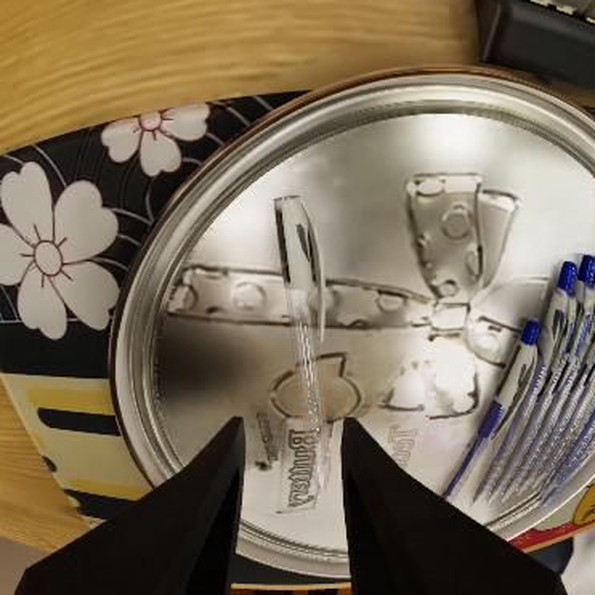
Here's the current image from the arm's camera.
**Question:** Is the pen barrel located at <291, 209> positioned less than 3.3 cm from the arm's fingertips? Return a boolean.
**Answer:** False

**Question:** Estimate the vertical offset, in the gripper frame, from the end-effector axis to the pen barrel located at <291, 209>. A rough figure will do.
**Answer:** 6 cm up.

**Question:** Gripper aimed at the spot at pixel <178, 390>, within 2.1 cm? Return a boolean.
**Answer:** False

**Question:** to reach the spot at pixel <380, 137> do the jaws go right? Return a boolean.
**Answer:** True

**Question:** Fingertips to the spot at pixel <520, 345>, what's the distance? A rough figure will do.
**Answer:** 9 cm.

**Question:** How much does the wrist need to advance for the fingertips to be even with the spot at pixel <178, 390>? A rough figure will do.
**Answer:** 3 cm.

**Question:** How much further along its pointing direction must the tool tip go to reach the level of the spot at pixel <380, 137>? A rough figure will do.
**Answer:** 4 cm.

